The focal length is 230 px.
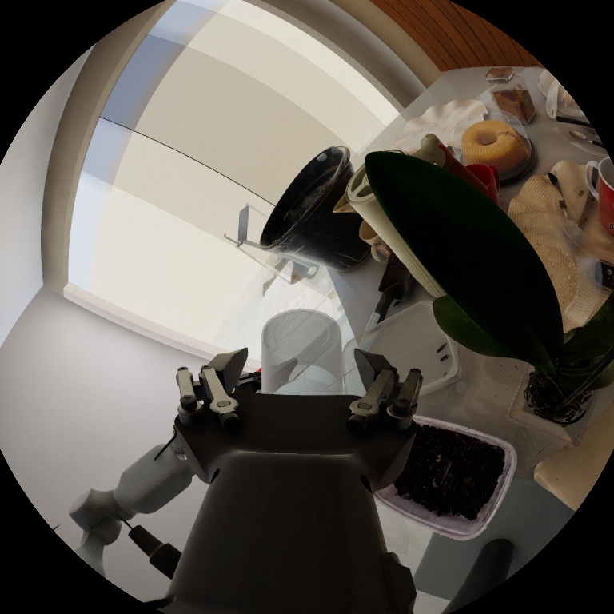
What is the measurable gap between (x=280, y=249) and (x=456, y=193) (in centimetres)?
42.1

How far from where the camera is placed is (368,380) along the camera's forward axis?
0.135 metres

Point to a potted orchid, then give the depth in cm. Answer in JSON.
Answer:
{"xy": [455, 214], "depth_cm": 12.7}

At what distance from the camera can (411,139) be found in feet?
2.031

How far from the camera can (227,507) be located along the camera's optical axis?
1.29 inches

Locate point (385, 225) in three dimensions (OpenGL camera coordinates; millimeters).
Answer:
(99, 102, -269)

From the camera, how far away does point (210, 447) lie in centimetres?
6.2

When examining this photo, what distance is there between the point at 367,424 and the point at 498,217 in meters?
0.161

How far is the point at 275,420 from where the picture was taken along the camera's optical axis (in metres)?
0.079

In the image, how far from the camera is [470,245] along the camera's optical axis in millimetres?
131

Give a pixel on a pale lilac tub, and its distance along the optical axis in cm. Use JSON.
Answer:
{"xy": [394, 504], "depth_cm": 23.4}

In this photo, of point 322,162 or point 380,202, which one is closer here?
point 380,202

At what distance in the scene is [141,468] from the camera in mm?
298

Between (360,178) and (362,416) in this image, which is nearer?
(362,416)

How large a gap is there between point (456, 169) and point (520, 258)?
18.0 cm

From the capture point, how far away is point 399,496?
25.4 centimetres

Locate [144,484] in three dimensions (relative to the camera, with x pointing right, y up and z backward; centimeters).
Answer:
(-30.5, -33.2, -27.0)

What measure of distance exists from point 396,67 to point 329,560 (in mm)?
1768

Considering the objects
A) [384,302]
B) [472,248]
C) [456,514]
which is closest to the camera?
[472,248]
